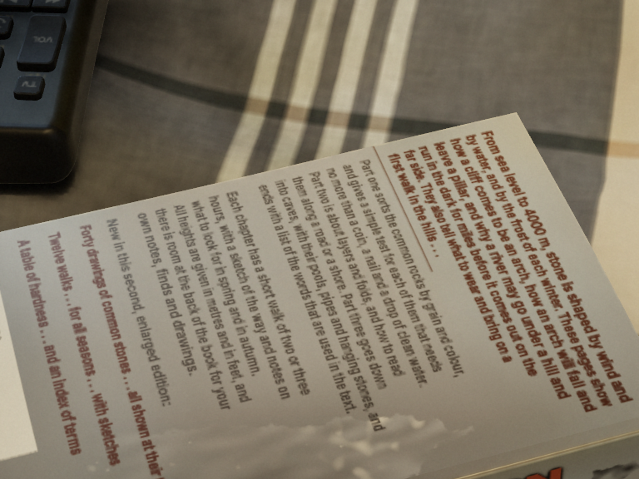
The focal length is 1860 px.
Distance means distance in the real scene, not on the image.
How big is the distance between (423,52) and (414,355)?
0.497ft

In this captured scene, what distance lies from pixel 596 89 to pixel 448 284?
0.127 metres

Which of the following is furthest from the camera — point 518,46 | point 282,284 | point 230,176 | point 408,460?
point 518,46

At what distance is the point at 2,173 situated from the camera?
1.625 feet

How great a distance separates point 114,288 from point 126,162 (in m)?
0.080

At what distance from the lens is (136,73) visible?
0.540m

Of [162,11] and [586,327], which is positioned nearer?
[586,327]

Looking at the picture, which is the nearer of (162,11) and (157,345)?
(157,345)

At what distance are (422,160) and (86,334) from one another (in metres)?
0.097

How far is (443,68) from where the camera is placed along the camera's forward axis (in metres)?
0.545

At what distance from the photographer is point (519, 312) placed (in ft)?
1.406

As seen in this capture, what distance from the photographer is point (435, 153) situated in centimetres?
46.6

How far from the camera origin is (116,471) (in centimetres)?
40.0

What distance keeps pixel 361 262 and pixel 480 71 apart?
122mm

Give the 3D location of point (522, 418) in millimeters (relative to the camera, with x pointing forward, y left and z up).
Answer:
(408, -45, -39)

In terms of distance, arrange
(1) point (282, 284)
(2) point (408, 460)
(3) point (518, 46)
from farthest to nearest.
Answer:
(3) point (518, 46) > (1) point (282, 284) > (2) point (408, 460)

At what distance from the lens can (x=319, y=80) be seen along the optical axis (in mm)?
544

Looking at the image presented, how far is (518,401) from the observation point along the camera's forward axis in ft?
1.348

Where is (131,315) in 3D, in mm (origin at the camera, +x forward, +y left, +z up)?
(431, 44, -18)

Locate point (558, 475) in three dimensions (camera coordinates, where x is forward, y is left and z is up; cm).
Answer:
(40.6, -5.2, -5.2)

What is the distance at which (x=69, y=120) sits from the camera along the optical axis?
490mm

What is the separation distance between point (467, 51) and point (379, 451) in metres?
0.180

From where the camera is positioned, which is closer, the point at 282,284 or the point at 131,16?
the point at 282,284
